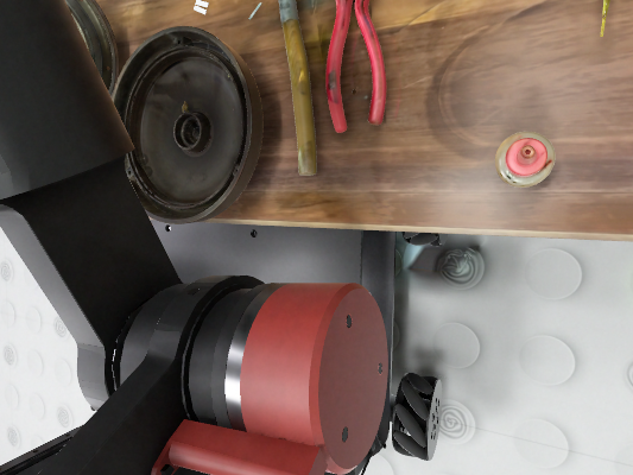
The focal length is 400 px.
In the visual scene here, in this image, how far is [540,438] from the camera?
75.9 cm

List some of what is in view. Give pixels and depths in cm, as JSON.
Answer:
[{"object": "red handled pliers", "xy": [336, 111], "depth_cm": 39.1}]

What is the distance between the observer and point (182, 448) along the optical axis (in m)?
0.128

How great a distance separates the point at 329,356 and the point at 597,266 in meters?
0.760

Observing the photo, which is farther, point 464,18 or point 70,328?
point 464,18

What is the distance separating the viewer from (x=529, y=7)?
1.063ft

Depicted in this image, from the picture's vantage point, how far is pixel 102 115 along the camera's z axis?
0.143m

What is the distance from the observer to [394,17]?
1.227 feet

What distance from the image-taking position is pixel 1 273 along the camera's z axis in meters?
1.574

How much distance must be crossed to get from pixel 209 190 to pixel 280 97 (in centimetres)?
12.7

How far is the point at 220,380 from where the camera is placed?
0.426 ft

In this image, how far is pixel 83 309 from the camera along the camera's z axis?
153mm

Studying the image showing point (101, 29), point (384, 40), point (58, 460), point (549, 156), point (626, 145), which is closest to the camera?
point (58, 460)

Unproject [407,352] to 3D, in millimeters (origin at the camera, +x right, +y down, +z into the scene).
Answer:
(198, 248, 867)

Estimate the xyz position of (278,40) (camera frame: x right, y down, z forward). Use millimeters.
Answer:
(-40, -210, 432)

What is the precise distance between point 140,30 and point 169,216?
0.258 meters

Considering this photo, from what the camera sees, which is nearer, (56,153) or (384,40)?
(56,153)

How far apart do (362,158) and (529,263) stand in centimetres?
51.5
